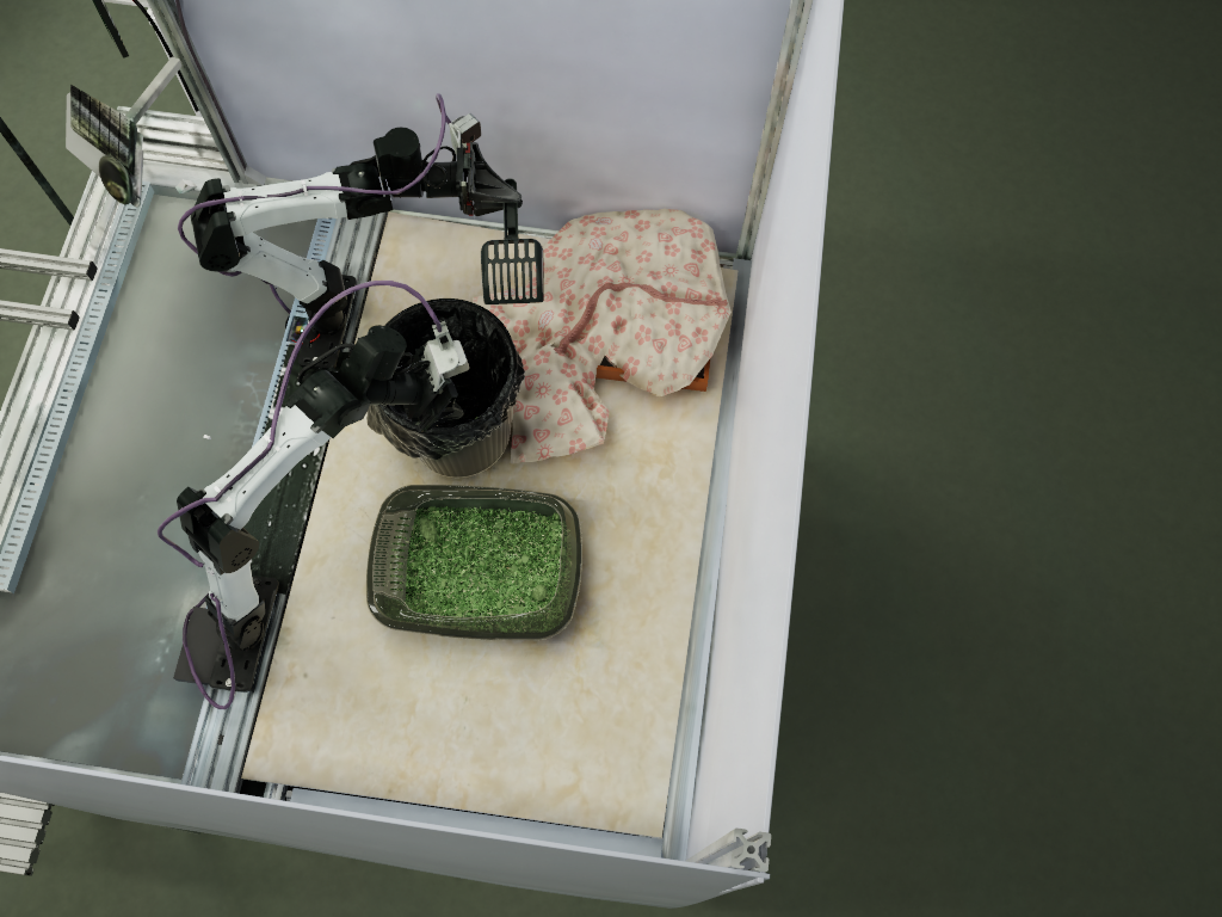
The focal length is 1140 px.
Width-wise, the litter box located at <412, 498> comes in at 0.36 m.
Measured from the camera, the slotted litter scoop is 1.84 m away.
